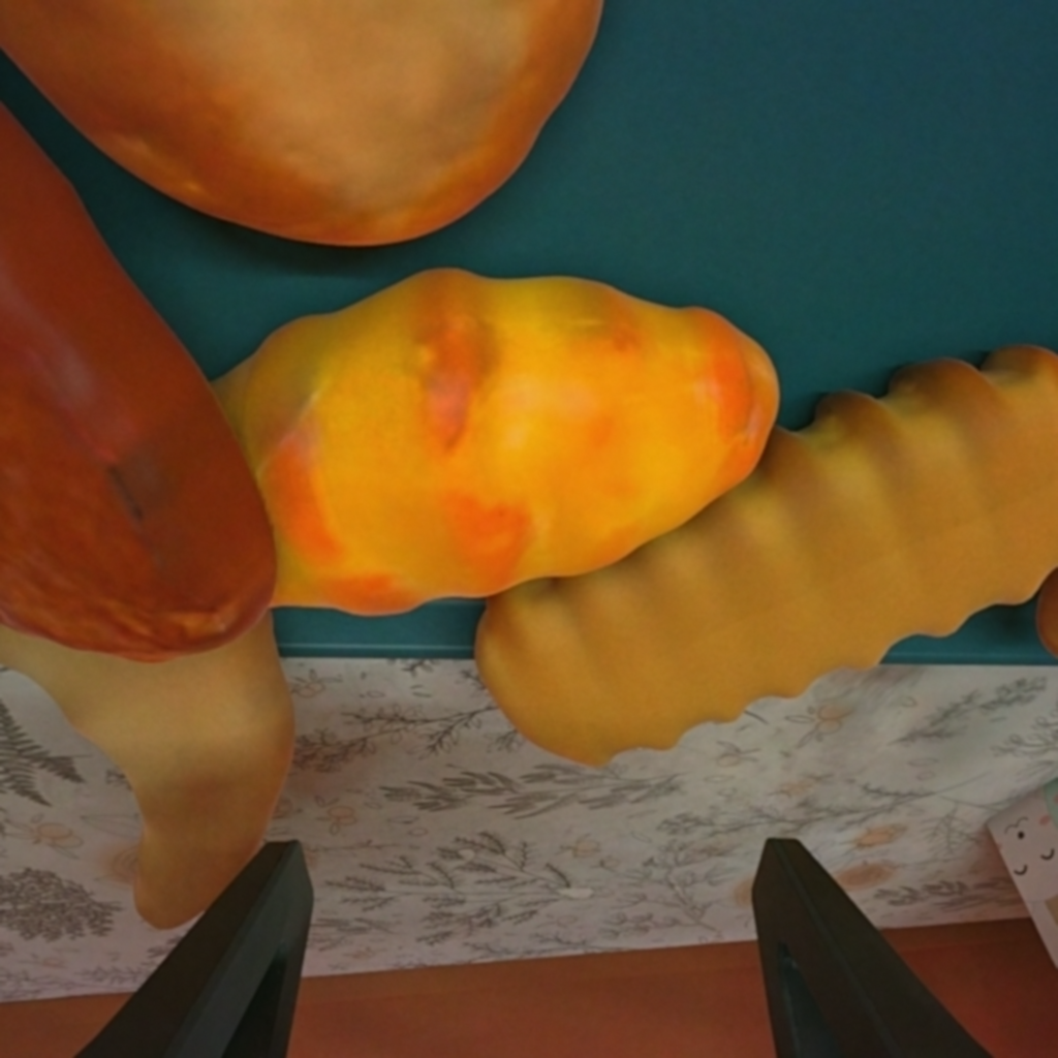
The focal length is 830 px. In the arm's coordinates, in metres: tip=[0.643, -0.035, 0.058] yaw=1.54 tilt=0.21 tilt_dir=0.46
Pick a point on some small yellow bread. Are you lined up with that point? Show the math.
Small yellow bread: pixel (376, 480)
Going straight down, the gripper lands at: (502, 590)
Offset right in the picture ≈ -0.021 m
Offset up in the picture ≈ 0.032 m
Picture right, in the arm's axes = (cos(yaw), sin(yaw)) = (cos(1.54), sin(1.54)) = (0.031, 1.000)
Picture up, in the arm's axes = (-sin(yaw), cos(yaw)) = (-1.000, 0.031)
Move = offset right × picture right + offset up × picture up = -0.021 × (0.031, 1.000) + 0.032 × (-1.000, 0.031) = (-0.033, -0.020) m
New position = tip + move = (0.643, -0.035) + (-0.033, -0.020) = (0.610, -0.055) m
Distance to move = √((-0.033)² + (-0.020)²) = 0.039 m
Lined up (within 0.02 m)? 0.039 ≥ 0.02, so no
